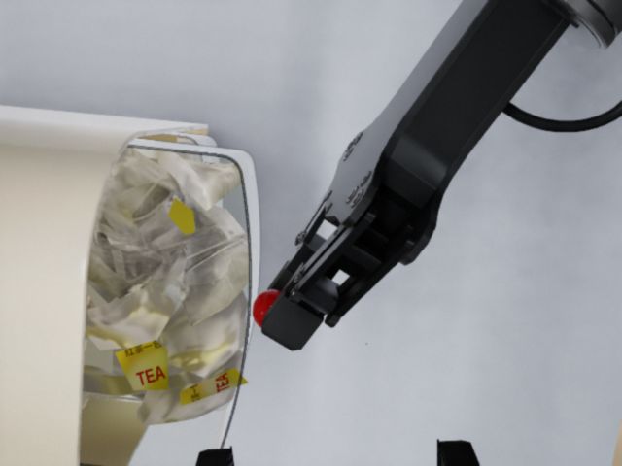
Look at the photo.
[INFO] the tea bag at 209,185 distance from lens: 232 mm.
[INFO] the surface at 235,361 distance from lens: 270 mm.
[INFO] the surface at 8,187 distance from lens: 175 mm.
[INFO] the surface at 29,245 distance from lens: 170 mm.
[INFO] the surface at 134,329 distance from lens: 262 mm.
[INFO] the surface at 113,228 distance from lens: 237 mm.
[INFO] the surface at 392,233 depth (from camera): 211 mm.
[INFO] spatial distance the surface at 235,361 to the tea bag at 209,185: 82 mm.
